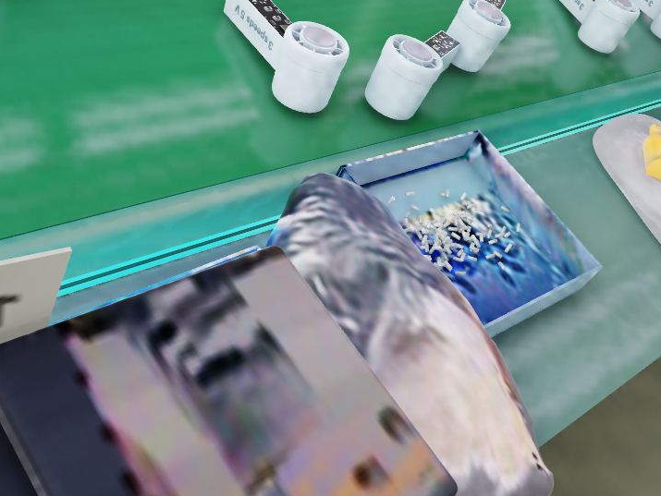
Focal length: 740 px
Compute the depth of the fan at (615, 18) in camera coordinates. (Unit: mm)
924
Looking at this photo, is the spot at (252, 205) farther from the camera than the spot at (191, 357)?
yes
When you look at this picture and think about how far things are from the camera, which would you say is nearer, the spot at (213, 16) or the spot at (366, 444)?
spot at (366, 444)
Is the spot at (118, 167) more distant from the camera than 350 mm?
yes
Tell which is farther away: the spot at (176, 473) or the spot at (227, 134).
spot at (227, 134)
